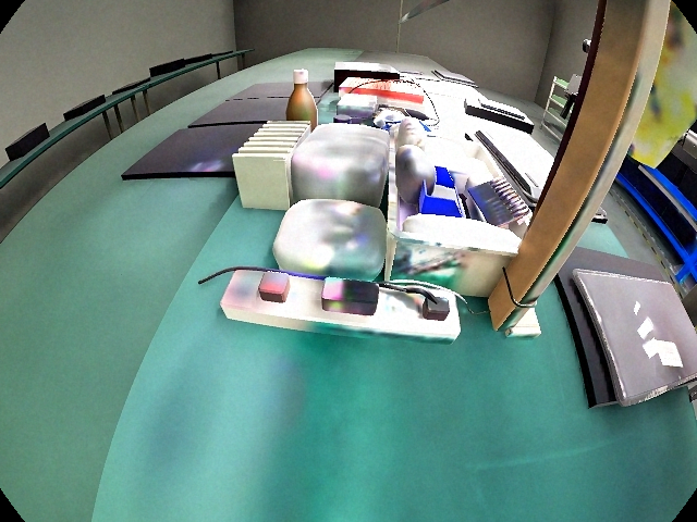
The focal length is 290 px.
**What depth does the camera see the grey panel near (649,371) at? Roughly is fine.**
About 23 cm

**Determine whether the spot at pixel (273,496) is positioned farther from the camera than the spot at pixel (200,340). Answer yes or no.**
No

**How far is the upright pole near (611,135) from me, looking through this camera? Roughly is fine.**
About 14 cm

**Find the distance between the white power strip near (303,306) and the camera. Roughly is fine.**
About 31 cm

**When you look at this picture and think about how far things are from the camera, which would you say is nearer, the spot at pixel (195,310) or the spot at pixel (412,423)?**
The spot at pixel (412,423)

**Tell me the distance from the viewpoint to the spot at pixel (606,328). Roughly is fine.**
About 28 cm

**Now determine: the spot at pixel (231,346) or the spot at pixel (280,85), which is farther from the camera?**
The spot at pixel (280,85)

